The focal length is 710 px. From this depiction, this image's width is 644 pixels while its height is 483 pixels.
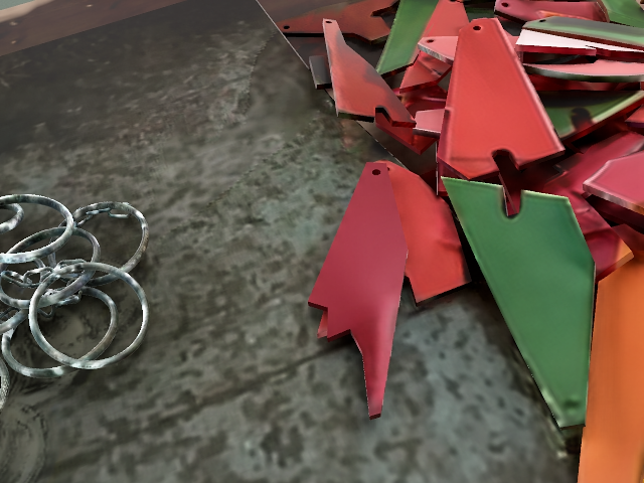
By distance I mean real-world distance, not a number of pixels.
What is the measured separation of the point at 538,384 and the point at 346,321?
1.71 inches

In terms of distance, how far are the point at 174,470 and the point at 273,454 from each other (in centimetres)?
2.1

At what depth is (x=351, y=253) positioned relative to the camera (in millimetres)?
173

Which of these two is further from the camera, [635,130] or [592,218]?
[635,130]

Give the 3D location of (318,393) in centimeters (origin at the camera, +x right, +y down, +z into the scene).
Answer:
(-0.1, 3.3, 15.5)

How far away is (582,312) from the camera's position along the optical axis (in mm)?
146

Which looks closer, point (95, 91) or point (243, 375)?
point (243, 375)

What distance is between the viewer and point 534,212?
0.538ft

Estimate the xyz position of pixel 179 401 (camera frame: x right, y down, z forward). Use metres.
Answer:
(-0.032, 0.036, 0.157)

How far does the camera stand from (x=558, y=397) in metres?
0.137

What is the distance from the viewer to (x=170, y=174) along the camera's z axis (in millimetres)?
205

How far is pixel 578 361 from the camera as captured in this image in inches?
5.52

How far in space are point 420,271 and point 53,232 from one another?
95 mm

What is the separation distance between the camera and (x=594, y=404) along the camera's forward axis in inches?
5.52

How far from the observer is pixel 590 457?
0.135 metres

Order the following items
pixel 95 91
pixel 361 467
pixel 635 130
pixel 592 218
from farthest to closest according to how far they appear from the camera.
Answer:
pixel 95 91 > pixel 635 130 > pixel 592 218 > pixel 361 467

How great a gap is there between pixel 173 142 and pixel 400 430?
114 mm
